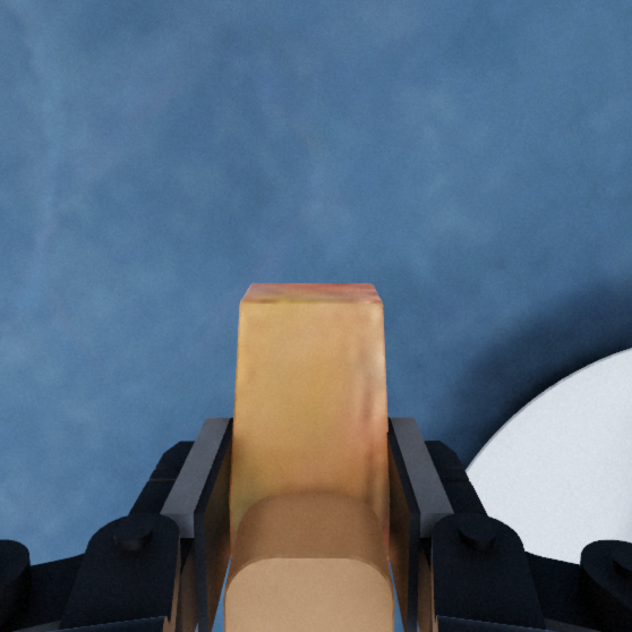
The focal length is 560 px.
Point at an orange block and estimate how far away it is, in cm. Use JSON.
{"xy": [314, 557], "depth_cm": 8.8}
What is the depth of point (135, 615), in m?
0.06
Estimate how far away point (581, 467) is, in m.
0.21
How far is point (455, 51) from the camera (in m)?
0.19
